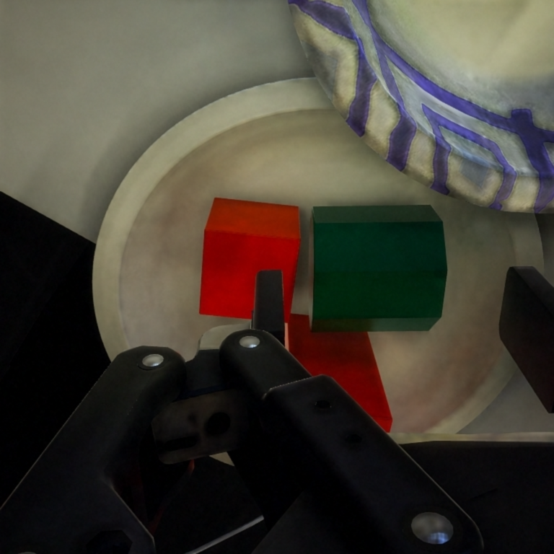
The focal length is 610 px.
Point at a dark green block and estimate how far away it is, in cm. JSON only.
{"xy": [387, 286], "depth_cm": 17.9}
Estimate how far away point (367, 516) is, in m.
0.07
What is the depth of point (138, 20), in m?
0.19
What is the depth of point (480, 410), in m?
0.23
